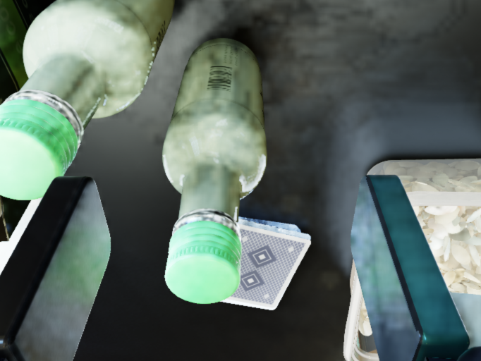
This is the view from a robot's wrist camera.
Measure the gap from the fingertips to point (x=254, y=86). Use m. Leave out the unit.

0.146

